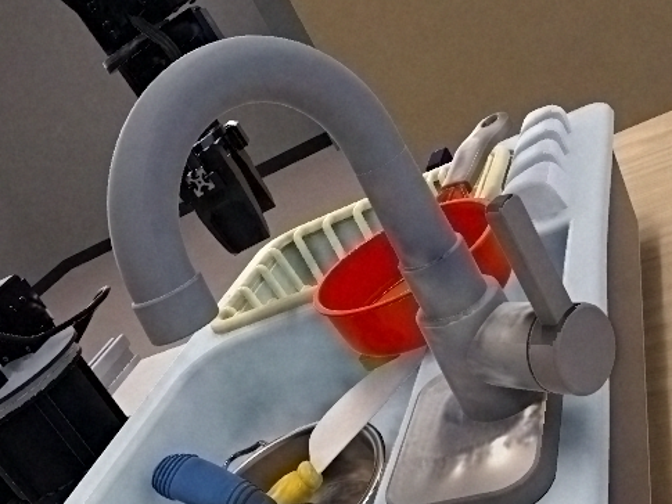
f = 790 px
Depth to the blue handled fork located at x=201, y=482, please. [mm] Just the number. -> 357
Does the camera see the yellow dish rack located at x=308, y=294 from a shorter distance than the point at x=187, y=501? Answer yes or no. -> No.
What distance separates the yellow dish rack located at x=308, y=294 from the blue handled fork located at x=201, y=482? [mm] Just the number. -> 130
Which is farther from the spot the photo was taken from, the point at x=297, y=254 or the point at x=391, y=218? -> point at x=297, y=254
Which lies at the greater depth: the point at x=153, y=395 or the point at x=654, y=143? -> point at x=654, y=143
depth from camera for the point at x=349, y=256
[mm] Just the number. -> 393
